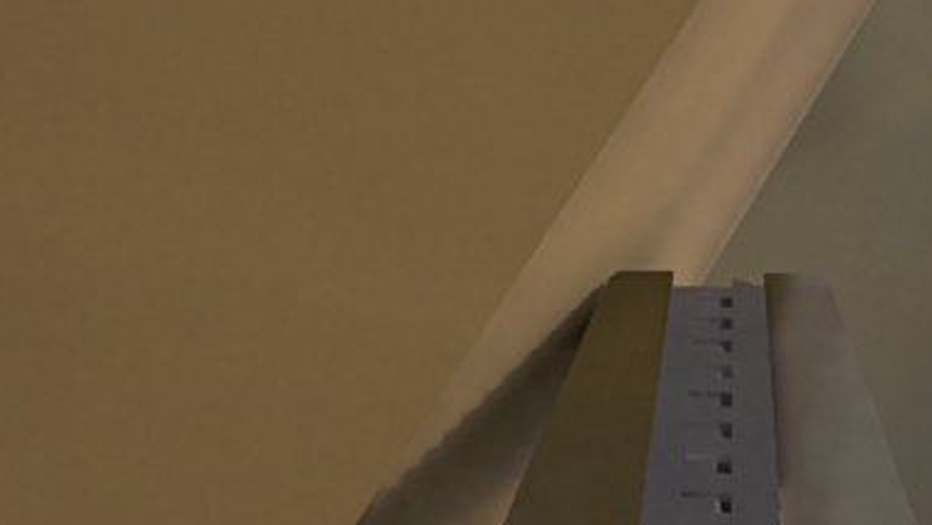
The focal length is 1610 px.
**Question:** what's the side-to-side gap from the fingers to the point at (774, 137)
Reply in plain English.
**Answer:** 0.004 m right.

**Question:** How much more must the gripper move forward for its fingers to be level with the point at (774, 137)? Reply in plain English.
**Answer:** Roughly 0.030 m ahead of the tips.

